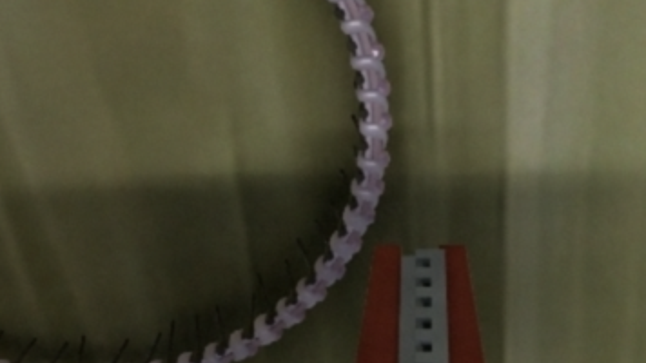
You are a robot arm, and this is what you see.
(1) The surface at [369, 358] is how far from the camera? Use a full sentence.
Solution: Seen from the camera, the surface at [369, 358] lies at a depth of 11.1 centimetres.
(2) Would the pink beaded headband located at [347, 236] be more than 40 centimetres from the camera in this shot? Answer yes or no.
Solution: no
(3) distance from camera to the surface at [465, 285]? Tell me briefly.
Solution: The camera depth at the surface at [465, 285] is 12.0 centimetres.
(4) how far is it the pink beaded headband located at [347, 236] to the surface at [351, 211]
Use a full sentence.
Solution: Going straight from the pink beaded headband located at [347, 236] to the surface at [351, 211] covers 0.6 centimetres.
